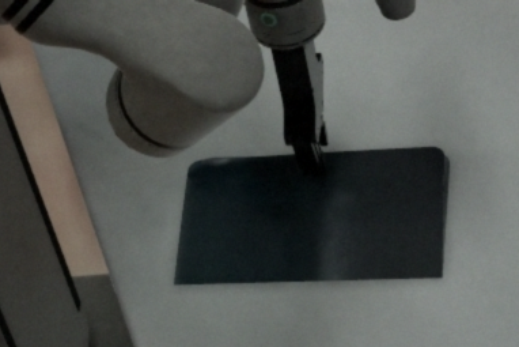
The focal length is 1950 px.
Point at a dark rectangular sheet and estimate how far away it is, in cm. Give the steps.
Location: (383, 191)
Edge pixels: (182, 219), (446, 212)
Size in the image = sqrt((446 - 182)^2 + (219 - 212)^2) = 264 px
True size: about 21.2 cm
Depth = focal length * true size / size in the image = 1950 * 21.2 / 264 = 156.6 cm
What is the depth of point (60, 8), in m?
1.17
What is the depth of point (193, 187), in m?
1.58
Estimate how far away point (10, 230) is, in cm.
182.9
